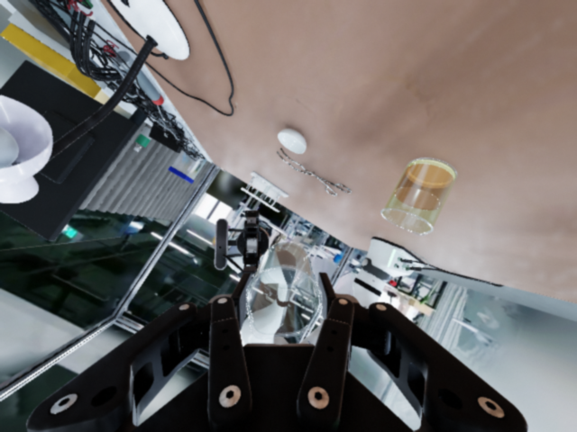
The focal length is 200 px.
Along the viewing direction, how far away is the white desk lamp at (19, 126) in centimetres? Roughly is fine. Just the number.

25

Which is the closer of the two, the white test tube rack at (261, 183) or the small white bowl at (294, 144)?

small white bowl

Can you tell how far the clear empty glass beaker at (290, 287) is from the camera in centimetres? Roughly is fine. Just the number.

20

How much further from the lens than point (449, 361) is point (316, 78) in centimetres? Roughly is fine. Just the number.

20

